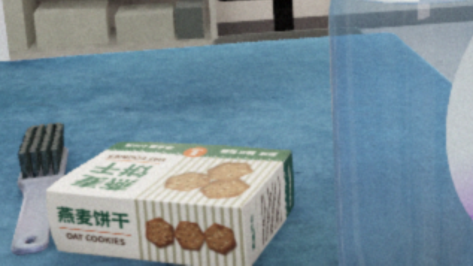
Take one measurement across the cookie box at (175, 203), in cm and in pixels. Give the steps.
Actual span ~ 17.4 cm
Edges: (46, 198), (292, 208)
Apparent span = sqrt((292 - 46)**2 + (208 - 198)**2) = 246 px
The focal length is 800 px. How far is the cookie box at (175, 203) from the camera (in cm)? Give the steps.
Distance from the camera = focal length * actual span / apparent span = 800 * 17.4 / 246 = 56.6 cm
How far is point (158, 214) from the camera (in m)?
0.54
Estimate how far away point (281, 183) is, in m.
0.59
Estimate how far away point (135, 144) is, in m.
0.64
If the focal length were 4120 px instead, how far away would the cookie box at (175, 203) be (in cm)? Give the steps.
Distance from the camera = focal length * actual span / apparent span = 4120 * 17.4 / 246 = 291.4 cm
